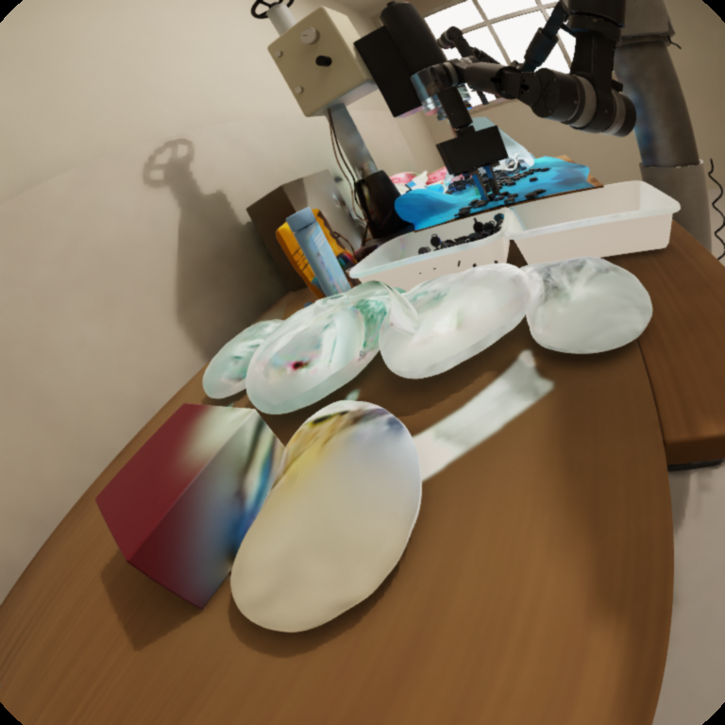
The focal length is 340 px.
> Seen from the camera, which is farther off, the cream bag located at [354, 515] or the light blue bottle located at [335, 278]?
The light blue bottle
> The spot at [264, 542] vs the spot at [521, 82]: is the first one farther from the camera?
No
> What is the distance between the camera and the spot at [467, 60]? I need it in m.
0.486 metres
> how far away is the maroon carton located at [192, 544] from the spot at [234, 117]
I need it in m.
1.500 metres
> Would the maroon carton located at [192, 544] be more than 0.6 metres from the camera in this shot?
No
